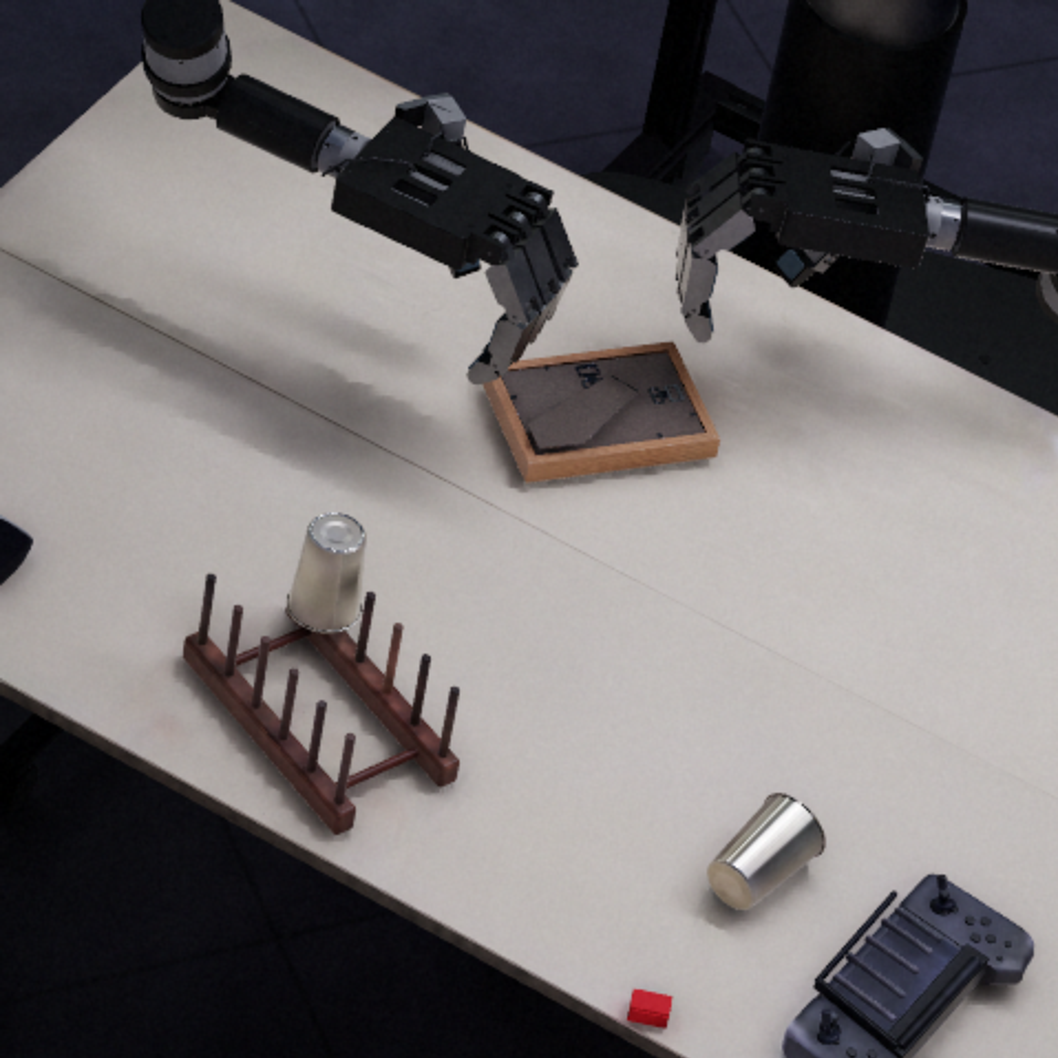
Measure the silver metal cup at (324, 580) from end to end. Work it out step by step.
Real size ~ 9.8 cm
Opposite edges: (321, 633), (329, 512)
Size in pixels = sqrt((329 - 321)**2 + (633 - 512)**2) = 121 px
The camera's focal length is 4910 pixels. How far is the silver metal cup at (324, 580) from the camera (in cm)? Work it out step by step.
Depth = focal length * real size / size in pixels = 4910 * 9.8 / 121 = 397.7 cm
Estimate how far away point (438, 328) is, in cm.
418.9
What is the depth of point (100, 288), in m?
4.155
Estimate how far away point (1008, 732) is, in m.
3.966
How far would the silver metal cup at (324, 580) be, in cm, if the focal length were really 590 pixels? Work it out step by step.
Depth = focal length * real size / size in pixels = 590 * 9.8 / 121 = 47.8 cm
